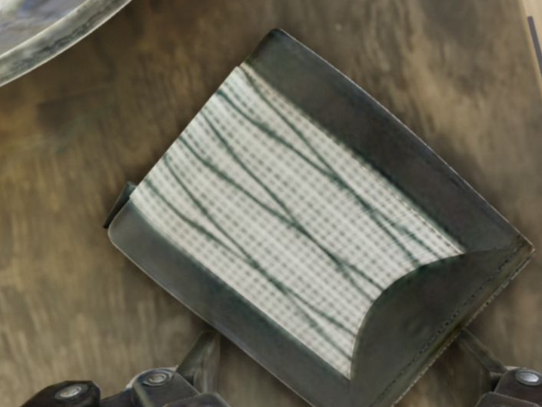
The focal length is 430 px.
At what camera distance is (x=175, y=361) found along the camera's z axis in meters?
0.166

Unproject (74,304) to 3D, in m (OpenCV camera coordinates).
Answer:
(-0.072, 0.037, 0.168)

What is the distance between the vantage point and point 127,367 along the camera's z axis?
0.167 meters

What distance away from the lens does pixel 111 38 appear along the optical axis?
16.4 cm

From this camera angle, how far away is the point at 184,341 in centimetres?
16.5

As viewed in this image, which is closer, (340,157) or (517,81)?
(340,157)

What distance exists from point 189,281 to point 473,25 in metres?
0.138

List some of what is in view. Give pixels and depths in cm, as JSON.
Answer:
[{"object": "black wallet", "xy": [329, 175], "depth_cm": 12.8}]

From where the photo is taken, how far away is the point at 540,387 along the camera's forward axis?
0.098m

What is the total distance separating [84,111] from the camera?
166 millimetres

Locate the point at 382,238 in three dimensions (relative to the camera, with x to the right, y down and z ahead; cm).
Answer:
(3.5, 1.1, 13.1)

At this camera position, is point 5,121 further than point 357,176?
Yes

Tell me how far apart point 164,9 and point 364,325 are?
0.440 feet

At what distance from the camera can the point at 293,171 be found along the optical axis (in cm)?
13.0

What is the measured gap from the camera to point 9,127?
168mm

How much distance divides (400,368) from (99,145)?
13.3 cm

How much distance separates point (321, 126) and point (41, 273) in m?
0.118
